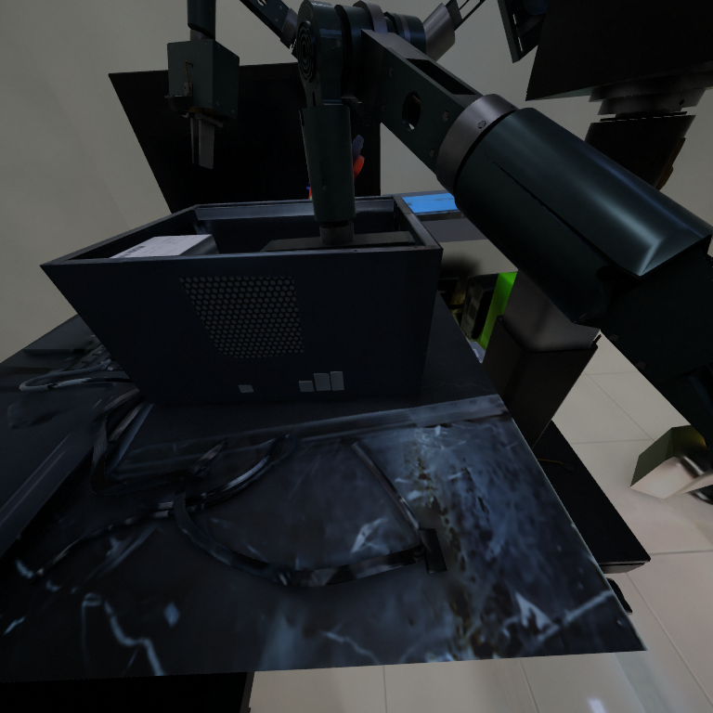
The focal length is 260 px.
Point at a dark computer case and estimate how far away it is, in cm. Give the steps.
Location: (213, 324)
Edge pixels: (70, 304), (436, 295)
Span in pixels = √((436 - 70)² + (304 - 295)²) = 366 px
Physical span ≈ 36.2 cm
Distance from the camera = focal length × physical span / span in pixels = 260 × 36.2 / 366 = 25.7 cm
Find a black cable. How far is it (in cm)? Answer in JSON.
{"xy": [98, 454], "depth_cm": 29.1}
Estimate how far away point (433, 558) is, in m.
0.21
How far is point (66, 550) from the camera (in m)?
0.24
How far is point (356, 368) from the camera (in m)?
0.32
